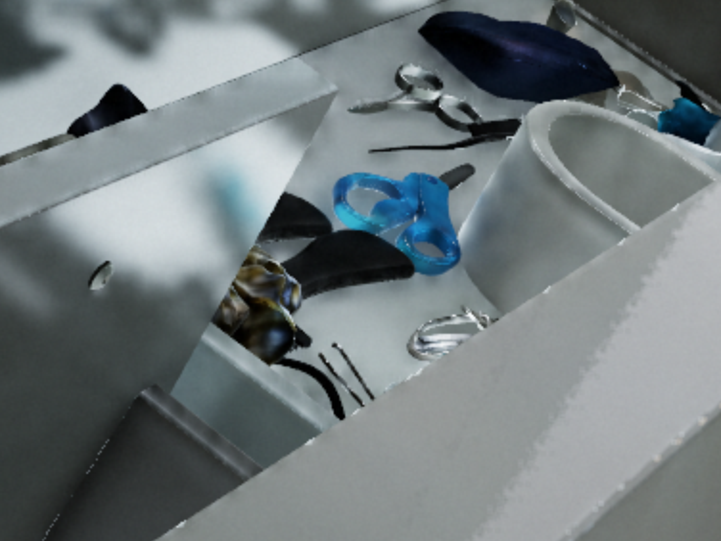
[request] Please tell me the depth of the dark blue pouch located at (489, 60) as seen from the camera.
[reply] Somewhere near 136.8 cm.
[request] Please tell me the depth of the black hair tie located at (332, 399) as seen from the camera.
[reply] Somewhere near 105.9 cm.
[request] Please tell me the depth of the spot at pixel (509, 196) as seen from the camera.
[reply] Somewhere near 119.4 cm.
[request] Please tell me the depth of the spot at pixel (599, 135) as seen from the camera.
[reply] Somewhere near 125.4 cm.
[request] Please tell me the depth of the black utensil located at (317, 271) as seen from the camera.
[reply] Somewhere near 112.8 cm.
